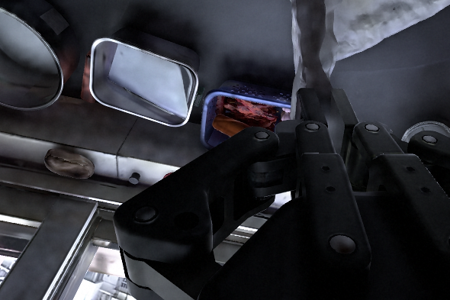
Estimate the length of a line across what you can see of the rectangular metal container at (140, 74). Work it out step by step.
True span ≈ 12.9 cm
Edge pixels: (90, 58), (196, 92)
Span in pixels = √((196 - 90)² + (92 - 58)²) = 111 px
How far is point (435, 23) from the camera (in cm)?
42.9
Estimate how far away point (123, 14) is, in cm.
45.5
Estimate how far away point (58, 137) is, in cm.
47.9
